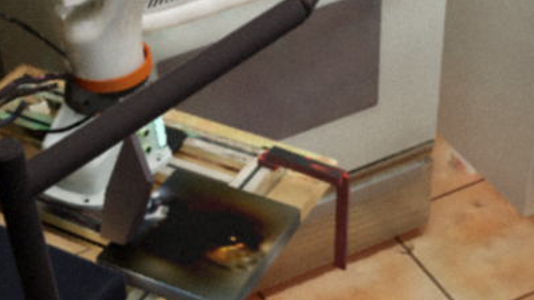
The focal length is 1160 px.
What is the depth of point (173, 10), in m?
1.907
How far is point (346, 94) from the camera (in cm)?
227.3
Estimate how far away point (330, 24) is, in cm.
214.6
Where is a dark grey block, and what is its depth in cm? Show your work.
Location: (133, 176)
Edge pixels: (115, 242), (140, 144)
Size in the image = √((140 - 115)² + (242 - 144)²) = 101 px
Real size ≈ 13.2 cm
Distance from the camera = focal length × real size / size in the image = 1160 × 13.2 / 101 = 151.6 cm
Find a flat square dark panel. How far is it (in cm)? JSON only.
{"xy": [184, 236], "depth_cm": 154.6}
